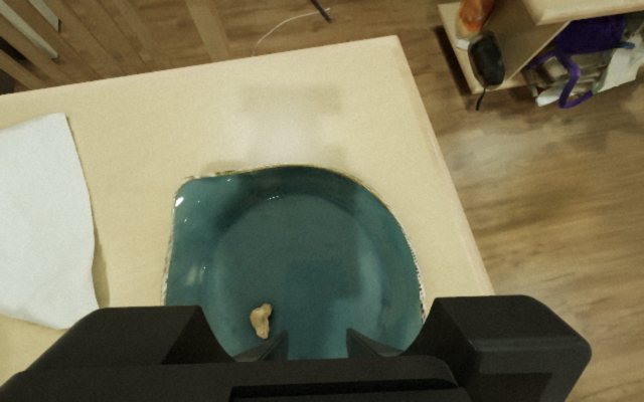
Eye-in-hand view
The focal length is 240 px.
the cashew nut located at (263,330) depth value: 17 centimetres
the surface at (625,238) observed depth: 101 centimetres
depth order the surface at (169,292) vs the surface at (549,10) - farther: the surface at (549,10)
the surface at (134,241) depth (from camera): 21 centimetres
